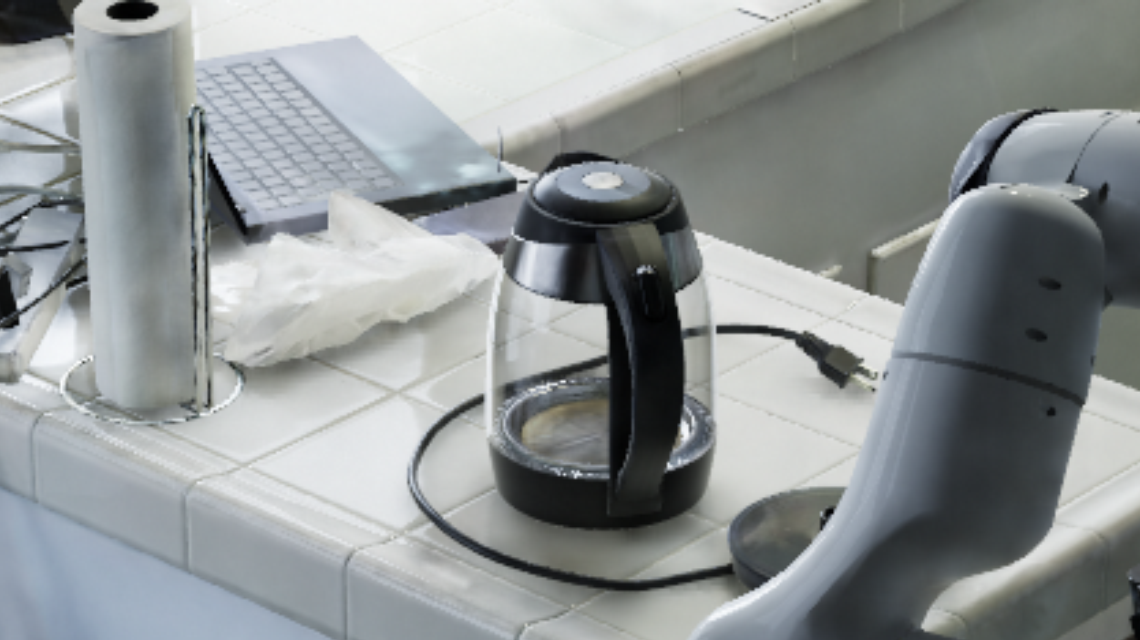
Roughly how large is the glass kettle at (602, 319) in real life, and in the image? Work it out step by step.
Real size ≈ 25.2 cm
Opposite edges: (602, 156), (602, 530)
Apparent size = 530 - 156 = 374 px
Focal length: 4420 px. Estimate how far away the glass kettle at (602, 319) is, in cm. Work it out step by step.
Depth = focal length × real size / apparent size = 4420 × 25.2 / 374 = 297.8 cm
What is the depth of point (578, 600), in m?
2.909
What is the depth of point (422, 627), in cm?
291.9
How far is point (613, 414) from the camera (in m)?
2.941
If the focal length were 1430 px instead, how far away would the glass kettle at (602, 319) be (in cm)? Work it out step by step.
Depth = focal length × real size / apparent size = 1430 × 25.2 / 374 = 96.4 cm
